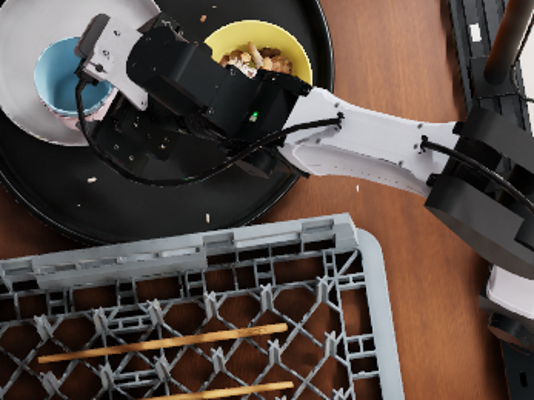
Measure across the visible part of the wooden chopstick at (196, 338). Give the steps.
Physical size ≈ 23.6 cm
Edges: (38, 360), (286, 327)
Size in pixels = √((286 − 38)² + (360 − 327)²) = 250 px
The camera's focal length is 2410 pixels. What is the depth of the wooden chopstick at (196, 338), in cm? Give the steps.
Depth = focal length × physical size / size in pixels = 2410 × 23.6 / 250 = 227.5 cm
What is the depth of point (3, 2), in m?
2.410
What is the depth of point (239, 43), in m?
2.387
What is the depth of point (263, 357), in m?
2.316
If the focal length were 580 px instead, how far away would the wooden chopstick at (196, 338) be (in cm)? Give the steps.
Depth = focal length × physical size / size in pixels = 580 × 23.6 / 250 = 54.8 cm
